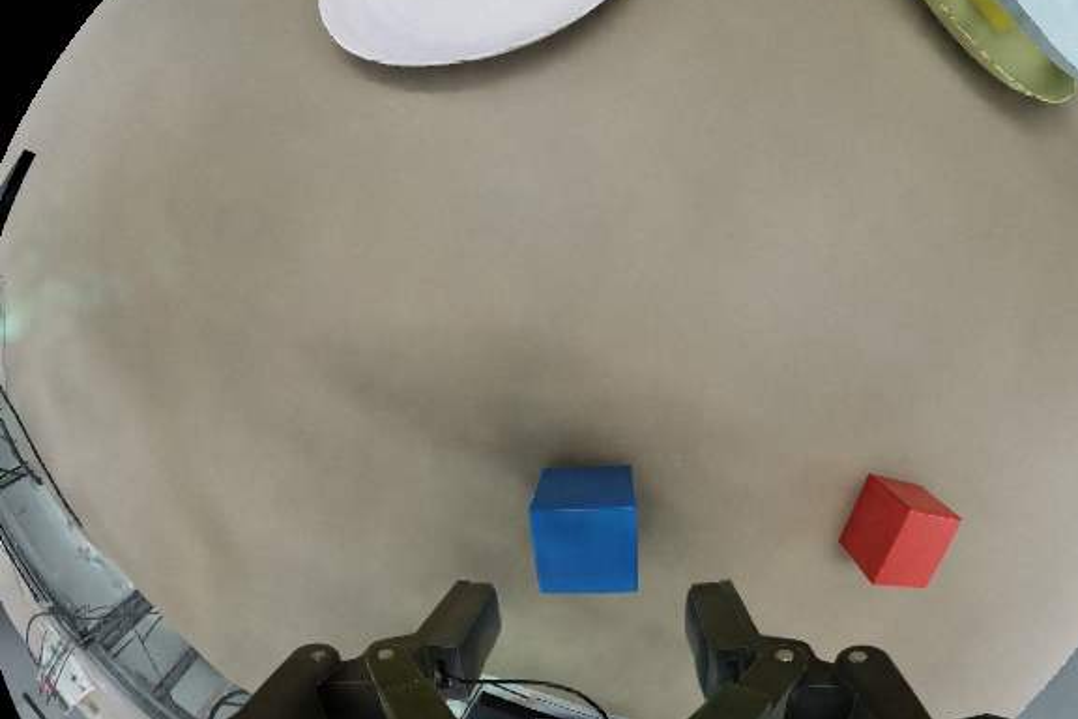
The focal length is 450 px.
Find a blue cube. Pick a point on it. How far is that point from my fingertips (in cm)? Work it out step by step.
Where the fingertips would meet: at (593, 596), depth ≈ 16.6 cm
Blue cube: at (571, 500), depth ≈ 20.2 cm
Ahead = object depth - fingertip depth = 20.2 - 16.6 = 3.6 cm
Right of the fingertips ≈ -1.0 cm
Down from the fingertips ≈ -3.2 cm
Distance = sqrt(ahead^2 + right^2 + down^2) = sqrt(3.6^2 + (-1.0)^2 + (-3.2)^2) = 4.9 cm
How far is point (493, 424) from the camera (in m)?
0.236
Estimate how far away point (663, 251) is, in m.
0.207
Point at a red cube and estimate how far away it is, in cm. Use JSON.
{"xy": [904, 553], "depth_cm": 20.1}
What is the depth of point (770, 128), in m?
0.184
